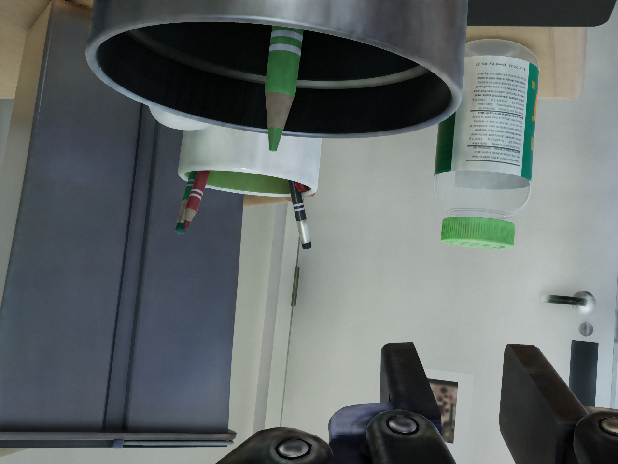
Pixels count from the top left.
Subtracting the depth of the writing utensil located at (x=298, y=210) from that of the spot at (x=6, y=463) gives 0.810 m.
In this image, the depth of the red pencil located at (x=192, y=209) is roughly 0.417 m.
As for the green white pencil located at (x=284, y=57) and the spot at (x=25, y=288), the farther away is the spot at (x=25, y=288).
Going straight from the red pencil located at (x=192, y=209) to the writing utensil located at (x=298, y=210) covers 0.083 m.
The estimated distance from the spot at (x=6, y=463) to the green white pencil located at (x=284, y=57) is 1.312 m.
